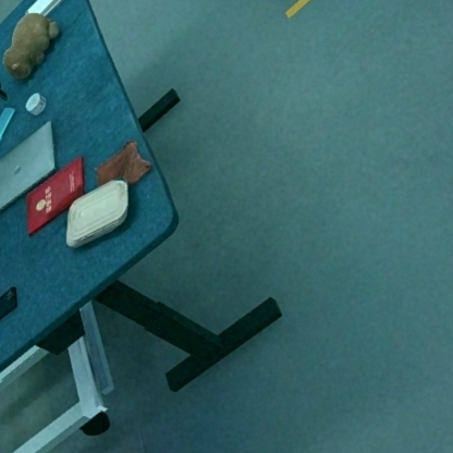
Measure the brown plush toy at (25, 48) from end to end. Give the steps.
Physical size ≈ 22.9 cm
Endpoints: (10, 75), (45, 16)
Size in the image = √((45 − 10)² + (75 − 16)²) = 69 px
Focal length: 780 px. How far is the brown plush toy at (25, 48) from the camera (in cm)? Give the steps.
Depth = focal length × physical size ÷ size in the image = 780 × 22.9 ÷ 69 = 258.9 cm
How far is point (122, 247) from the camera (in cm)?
198.2
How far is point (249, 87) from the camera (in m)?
3.056
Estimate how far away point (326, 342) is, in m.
2.332
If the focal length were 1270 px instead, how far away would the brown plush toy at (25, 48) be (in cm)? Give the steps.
Depth = focal length × physical size ÷ size in the image = 1270 × 22.9 ÷ 69 = 421.5 cm
